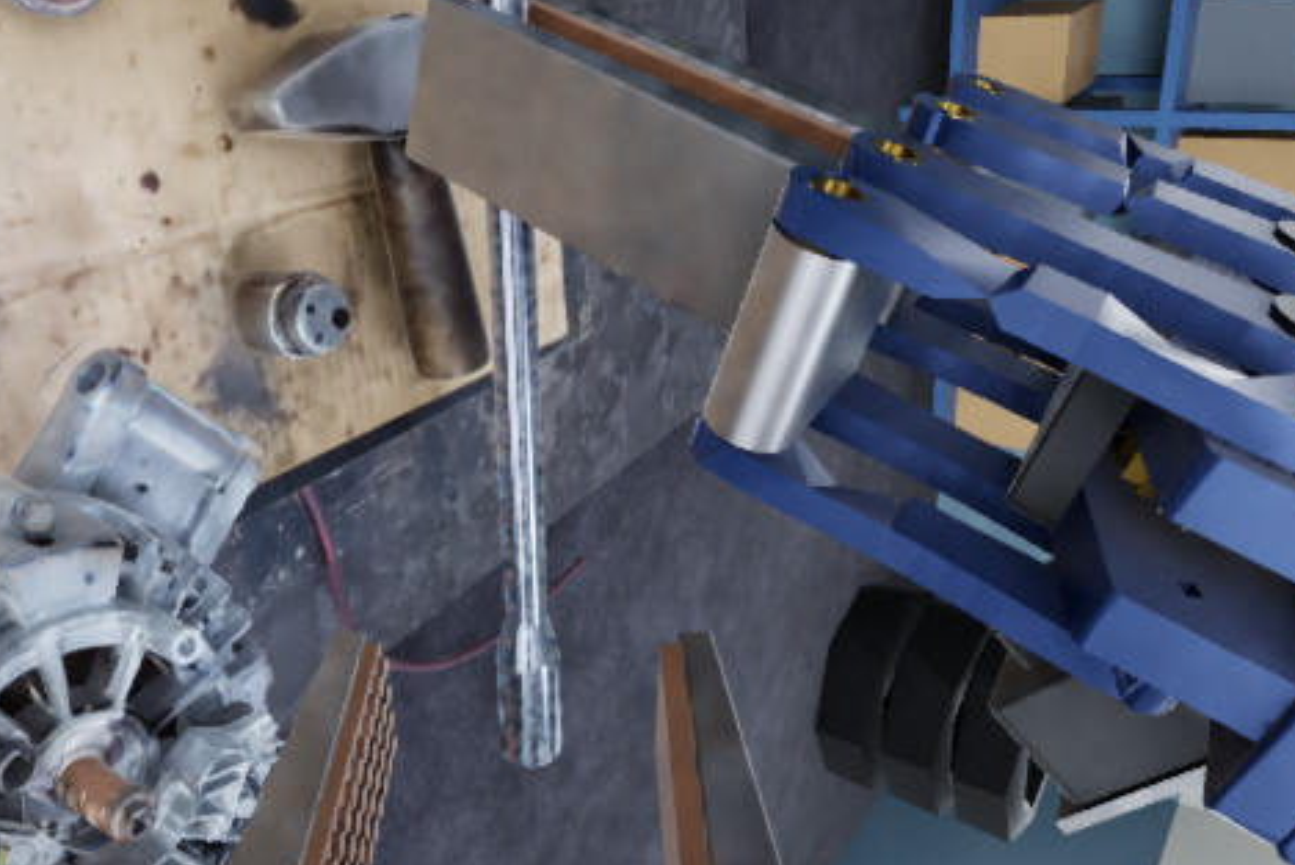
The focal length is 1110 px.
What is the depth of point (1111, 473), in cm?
11.2
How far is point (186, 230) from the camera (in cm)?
41.0
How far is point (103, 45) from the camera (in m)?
0.371
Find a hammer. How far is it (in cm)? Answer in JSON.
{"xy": [374, 106], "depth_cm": 42.4}
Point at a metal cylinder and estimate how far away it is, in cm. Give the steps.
Position in the image: (299, 297)
Edges: (229, 307), (350, 319)
Apparent size = sqrt((350 - 229)**2 + (319 - 307)**2) = 122 px
True size ~ 4.6 cm
Depth = focal length * true size / apparent size = 1110 * 4.6 / 122 = 41.9 cm
